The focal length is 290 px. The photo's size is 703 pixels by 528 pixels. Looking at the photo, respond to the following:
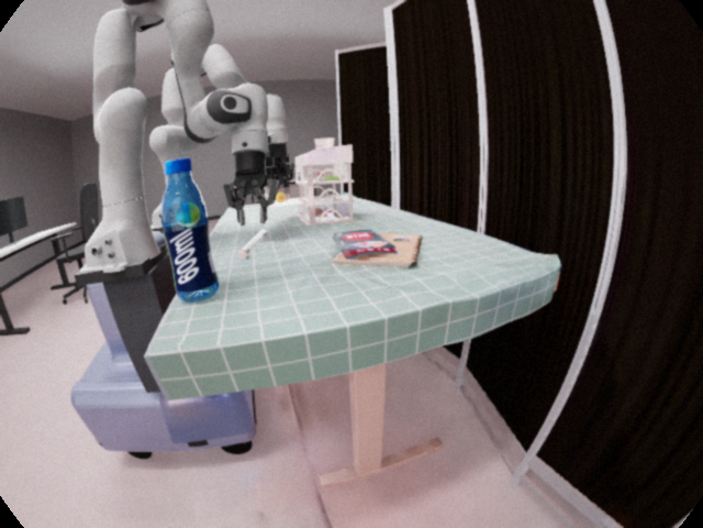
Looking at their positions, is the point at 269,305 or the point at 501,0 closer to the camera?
the point at 269,305

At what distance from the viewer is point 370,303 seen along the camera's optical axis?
38.0 centimetres

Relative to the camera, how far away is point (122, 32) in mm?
346

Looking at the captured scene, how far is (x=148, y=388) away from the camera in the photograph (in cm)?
59.9

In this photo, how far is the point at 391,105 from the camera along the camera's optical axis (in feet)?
3.915

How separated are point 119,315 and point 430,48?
4.449 ft

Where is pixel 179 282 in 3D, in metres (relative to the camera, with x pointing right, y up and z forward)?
(-0.249, -0.026, 0.368)

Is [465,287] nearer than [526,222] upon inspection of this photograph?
Yes

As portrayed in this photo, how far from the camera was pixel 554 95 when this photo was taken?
48.0cm

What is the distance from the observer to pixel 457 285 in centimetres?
42.2

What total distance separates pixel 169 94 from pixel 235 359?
41.21 inches

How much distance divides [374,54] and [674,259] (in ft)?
6.113

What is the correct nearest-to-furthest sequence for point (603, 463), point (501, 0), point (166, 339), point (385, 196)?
point (166, 339) → point (603, 463) → point (501, 0) → point (385, 196)

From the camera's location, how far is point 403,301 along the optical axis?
0.379 metres

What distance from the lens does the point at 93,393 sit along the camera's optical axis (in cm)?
56.2

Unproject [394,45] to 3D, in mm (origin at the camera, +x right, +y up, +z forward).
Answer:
(201, 1012, 1070)

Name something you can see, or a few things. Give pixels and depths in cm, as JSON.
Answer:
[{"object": "blue plastic bottle", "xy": [190, 238], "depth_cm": 35.5}, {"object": "drawer organizer", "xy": [321, 173], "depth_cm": 84.1}]

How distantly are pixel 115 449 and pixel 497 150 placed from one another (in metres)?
1.592
